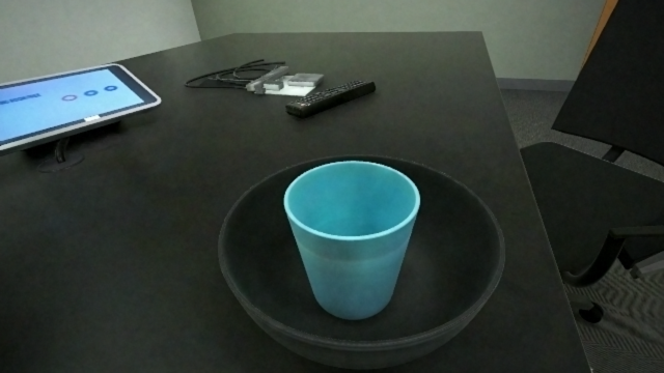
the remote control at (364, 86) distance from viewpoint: 0.620 m.
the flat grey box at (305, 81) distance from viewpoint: 0.688 m.
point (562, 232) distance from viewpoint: 0.665 m.
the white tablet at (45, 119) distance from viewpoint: 0.460 m.
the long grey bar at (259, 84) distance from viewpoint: 0.687 m.
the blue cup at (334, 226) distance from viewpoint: 0.230 m.
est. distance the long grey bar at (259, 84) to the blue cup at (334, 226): 0.550 m.
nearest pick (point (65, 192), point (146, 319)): Point (146, 319).
